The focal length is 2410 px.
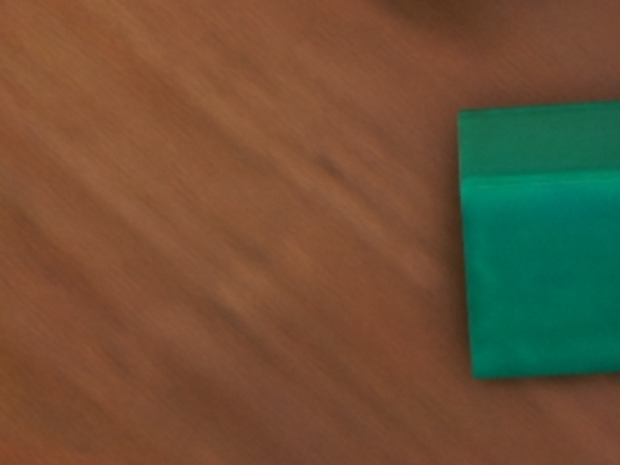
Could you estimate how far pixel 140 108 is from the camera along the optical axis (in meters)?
0.347

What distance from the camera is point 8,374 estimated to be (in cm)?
33.4

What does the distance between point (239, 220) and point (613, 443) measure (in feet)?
0.199

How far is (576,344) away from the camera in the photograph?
32.4cm

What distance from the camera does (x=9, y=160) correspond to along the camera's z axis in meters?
0.346

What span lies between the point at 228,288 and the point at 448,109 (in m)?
0.041

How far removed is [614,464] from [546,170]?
0.040 meters

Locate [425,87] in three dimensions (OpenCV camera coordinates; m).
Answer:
(0.017, -0.021, 0.344)

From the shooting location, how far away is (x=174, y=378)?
1.087ft

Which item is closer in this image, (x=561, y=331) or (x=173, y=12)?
(x=561, y=331)

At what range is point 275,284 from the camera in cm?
33.5

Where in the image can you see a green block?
(604,301)

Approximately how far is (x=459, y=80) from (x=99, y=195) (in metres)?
0.054

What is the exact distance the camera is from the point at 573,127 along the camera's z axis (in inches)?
13.04

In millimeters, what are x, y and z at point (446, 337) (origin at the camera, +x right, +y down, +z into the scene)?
(19, 14, 330)

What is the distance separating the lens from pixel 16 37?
0.353 meters
